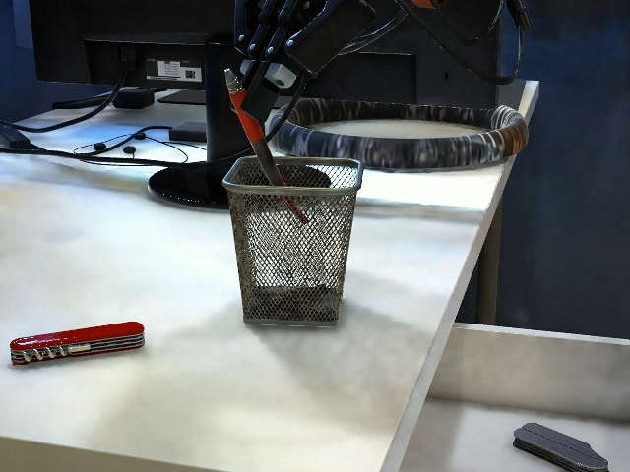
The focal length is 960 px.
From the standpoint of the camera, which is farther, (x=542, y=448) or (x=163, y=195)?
(x=163, y=195)

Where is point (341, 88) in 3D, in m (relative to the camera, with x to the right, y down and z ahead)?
(0.028, -0.158, 1.032)

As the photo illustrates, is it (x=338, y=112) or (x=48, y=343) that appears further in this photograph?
(x=338, y=112)

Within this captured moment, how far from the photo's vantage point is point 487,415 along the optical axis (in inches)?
34.42

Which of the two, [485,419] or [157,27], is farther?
[157,27]

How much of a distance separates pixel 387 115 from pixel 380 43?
20.01 inches

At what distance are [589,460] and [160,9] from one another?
64.0cm

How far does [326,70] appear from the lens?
3.386 feet

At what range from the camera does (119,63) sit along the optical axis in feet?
3.687

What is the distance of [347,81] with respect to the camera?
1027mm

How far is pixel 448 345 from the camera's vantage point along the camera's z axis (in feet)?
2.911

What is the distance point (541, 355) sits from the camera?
2.843 ft

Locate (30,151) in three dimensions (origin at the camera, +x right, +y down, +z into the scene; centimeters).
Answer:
(-36.5, -10.8, 123.0)

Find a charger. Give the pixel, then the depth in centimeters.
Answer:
(133, 99), 156.7 centimeters

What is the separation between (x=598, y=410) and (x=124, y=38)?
646 millimetres

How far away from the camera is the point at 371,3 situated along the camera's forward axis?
96.5 centimetres

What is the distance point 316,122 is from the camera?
4.707ft

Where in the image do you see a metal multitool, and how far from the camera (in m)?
(535, 436), 0.814 m

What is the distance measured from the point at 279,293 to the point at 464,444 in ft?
0.755

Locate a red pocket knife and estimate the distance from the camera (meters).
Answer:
(31,352), 0.642 meters
